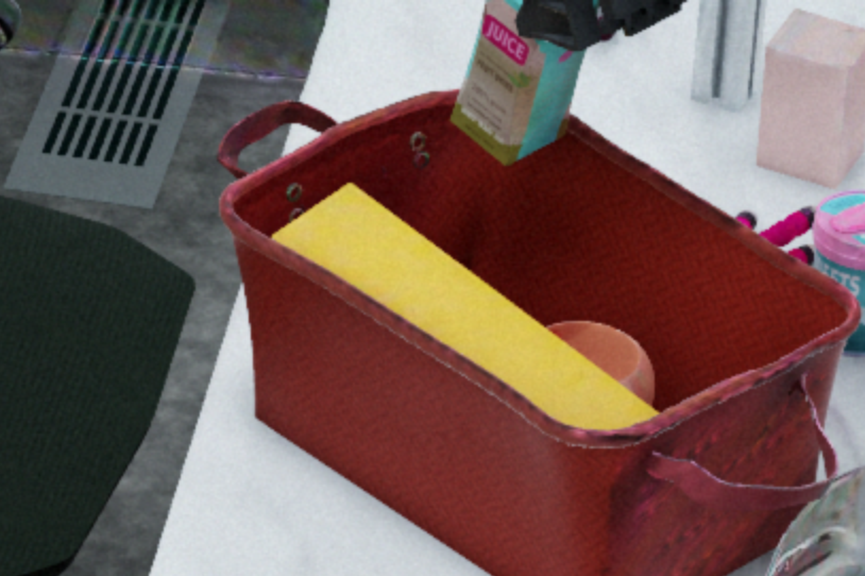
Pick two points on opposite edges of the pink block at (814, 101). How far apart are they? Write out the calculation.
Physical size ≈ 11.6 cm
Edges: (805, 180), (825, 17)
Size in the image = sqrt((825 - 805)^2 + (180 - 17)^2) = 164 px
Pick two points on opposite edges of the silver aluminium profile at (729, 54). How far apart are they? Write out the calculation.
Physical size ≈ 4.9 cm
Edges: (695, 51), (760, 57)
Size in the image = sqrt((760 - 695)^2 + (57 - 51)^2) = 65 px
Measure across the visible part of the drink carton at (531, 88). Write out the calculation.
Physical size ≈ 7.1 cm
Edges: (467, 69), (571, 100)
Size in the image = sqrt((571 - 467)^2 + (100 - 69)^2) = 109 px
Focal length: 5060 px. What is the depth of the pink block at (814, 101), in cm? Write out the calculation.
Distance = focal length * physical size / size in the image = 5060 * 11.6 / 164 = 357.9 cm
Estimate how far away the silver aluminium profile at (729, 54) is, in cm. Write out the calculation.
Distance = focal length * physical size / size in the image = 5060 * 4.9 / 65 = 381.4 cm
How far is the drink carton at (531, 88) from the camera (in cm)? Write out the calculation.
Distance = focal length * physical size / size in the image = 5060 * 7.1 / 109 = 329.6 cm
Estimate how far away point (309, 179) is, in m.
3.267
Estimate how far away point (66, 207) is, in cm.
479.1
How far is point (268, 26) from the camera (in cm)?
508.4
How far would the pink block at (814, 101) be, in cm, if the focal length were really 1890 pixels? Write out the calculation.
Distance = focal length * physical size / size in the image = 1890 * 11.6 / 164 = 133.7 cm
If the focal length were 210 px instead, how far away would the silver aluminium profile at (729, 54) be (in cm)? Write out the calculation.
Distance = focal length * physical size / size in the image = 210 * 4.9 / 65 = 15.8 cm
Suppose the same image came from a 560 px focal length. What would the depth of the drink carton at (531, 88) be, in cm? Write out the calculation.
Distance = focal length * physical size / size in the image = 560 * 7.1 / 109 = 36.5 cm
